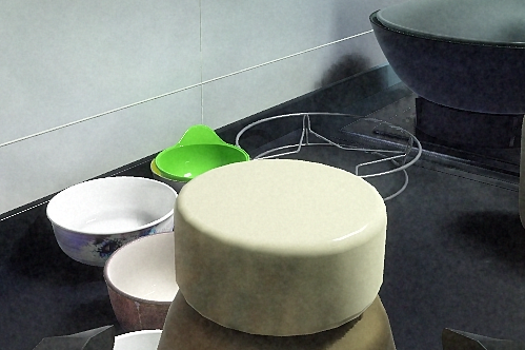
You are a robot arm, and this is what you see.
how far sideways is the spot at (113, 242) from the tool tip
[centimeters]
Left 13.5 cm
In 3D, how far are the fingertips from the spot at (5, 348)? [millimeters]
Roughly 402 mm
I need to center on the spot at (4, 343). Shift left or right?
Left
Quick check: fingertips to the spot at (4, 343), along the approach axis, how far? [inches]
Roughly 13.1 in
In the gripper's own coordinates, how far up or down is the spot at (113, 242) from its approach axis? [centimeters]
Down 4.6 cm
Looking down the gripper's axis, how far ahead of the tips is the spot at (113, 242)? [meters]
Roughly 0.404 m
